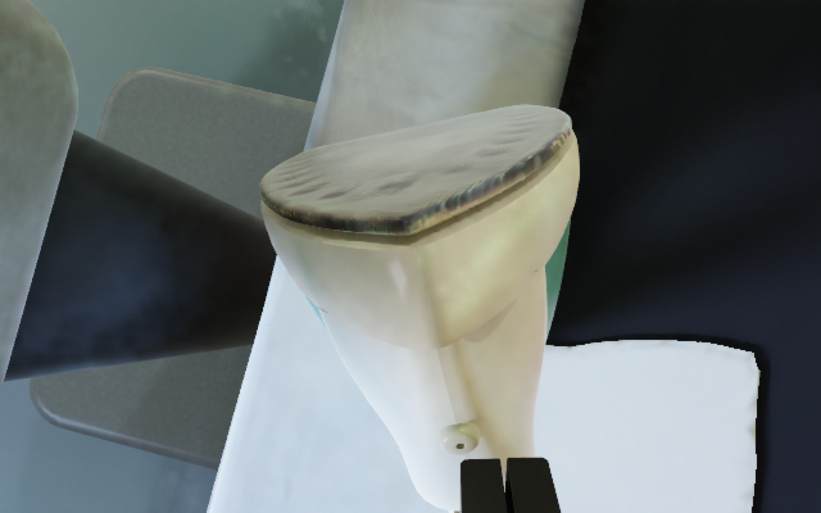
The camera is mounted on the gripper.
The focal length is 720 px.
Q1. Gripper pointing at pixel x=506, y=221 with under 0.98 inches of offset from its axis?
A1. no

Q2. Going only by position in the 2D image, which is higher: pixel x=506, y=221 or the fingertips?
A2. pixel x=506, y=221

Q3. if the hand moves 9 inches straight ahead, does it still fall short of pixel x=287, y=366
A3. no

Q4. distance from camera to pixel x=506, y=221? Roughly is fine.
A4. 5 inches

